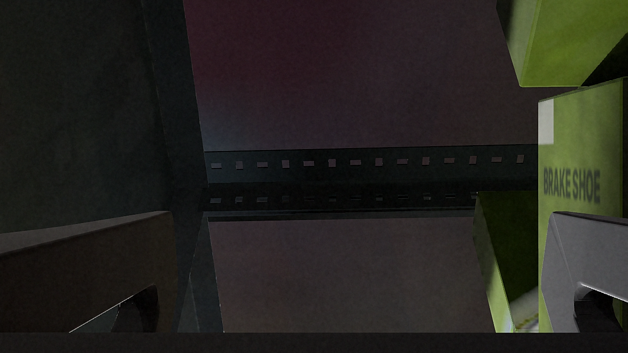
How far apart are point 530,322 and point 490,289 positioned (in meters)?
0.07

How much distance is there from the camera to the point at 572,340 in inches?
1.52

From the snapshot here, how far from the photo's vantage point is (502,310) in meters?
0.47

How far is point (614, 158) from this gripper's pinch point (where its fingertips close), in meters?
0.22

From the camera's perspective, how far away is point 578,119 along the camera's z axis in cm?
34.8

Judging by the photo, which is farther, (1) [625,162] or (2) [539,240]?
(2) [539,240]

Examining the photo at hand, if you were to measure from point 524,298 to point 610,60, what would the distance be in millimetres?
176

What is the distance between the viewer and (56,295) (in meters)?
0.07

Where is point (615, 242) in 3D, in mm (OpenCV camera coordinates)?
(39, 9, 93)

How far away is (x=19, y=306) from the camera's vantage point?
0.203ft

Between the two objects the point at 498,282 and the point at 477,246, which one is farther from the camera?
the point at 477,246

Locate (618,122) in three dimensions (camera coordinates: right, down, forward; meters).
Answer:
(0.126, -0.022, 0.300)

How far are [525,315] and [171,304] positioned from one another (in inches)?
14.46

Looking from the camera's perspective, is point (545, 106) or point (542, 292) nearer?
point (542, 292)

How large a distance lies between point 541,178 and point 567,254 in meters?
0.31

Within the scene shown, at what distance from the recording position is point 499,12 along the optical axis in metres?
0.39

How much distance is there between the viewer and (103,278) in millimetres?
83

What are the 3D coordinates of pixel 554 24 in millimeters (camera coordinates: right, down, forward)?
(108, -68, 326)

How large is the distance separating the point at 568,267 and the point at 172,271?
62mm

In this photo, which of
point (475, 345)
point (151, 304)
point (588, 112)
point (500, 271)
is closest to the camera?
point (475, 345)

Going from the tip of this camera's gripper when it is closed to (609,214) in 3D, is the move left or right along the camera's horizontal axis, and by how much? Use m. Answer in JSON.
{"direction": "right", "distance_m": 0.119}

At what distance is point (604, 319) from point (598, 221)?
1.7 cm

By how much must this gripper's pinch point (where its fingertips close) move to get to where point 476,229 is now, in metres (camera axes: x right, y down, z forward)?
(0.116, 0.028, 0.433)

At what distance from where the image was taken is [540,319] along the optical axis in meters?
0.41

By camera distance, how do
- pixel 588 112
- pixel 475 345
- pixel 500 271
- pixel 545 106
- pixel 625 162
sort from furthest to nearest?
pixel 500 271 → pixel 545 106 → pixel 588 112 → pixel 625 162 → pixel 475 345

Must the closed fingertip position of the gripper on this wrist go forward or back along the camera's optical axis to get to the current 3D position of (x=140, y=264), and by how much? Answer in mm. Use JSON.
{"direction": "back", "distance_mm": 24}

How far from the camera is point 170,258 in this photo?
0.12m
